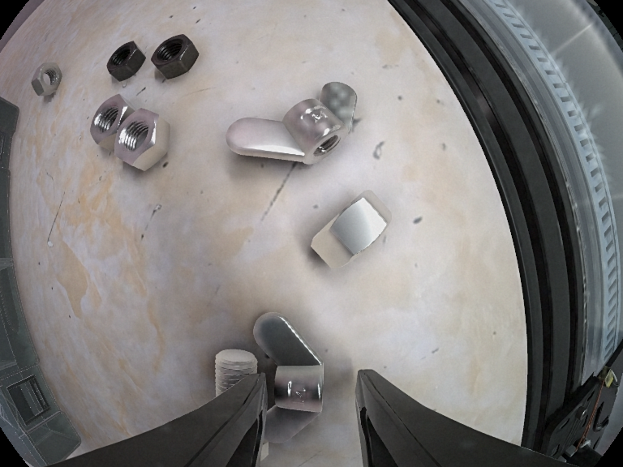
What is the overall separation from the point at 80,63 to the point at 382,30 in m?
0.20

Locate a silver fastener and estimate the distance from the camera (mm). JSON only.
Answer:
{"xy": [295, 400], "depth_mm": 71}

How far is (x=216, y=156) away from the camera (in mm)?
93

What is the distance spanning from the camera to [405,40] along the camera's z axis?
0.10 meters

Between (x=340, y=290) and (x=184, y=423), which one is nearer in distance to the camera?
(x=184, y=423)

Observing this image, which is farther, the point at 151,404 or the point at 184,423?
the point at 151,404

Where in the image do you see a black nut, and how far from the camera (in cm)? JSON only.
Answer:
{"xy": [132, 59], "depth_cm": 8.7}

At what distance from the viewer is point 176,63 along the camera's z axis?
0.09 meters

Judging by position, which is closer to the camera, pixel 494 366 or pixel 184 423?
pixel 184 423

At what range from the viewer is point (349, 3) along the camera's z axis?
9.6 centimetres

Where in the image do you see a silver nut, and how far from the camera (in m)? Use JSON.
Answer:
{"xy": [354, 237], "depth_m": 0.068}

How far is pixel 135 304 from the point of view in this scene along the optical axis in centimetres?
9.1

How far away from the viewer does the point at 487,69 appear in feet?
0.31

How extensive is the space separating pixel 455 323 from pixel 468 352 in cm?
1.8

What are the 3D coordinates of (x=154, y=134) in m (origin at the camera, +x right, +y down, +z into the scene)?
(-0.062, -0.039, 0.081)

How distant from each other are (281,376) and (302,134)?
0.08 m

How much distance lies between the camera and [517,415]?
0.09 meters

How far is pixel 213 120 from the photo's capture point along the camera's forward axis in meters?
0.09

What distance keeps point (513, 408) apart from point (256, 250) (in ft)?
0.55

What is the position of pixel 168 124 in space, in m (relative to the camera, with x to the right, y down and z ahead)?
(-0.062, -0.047, 0.091)
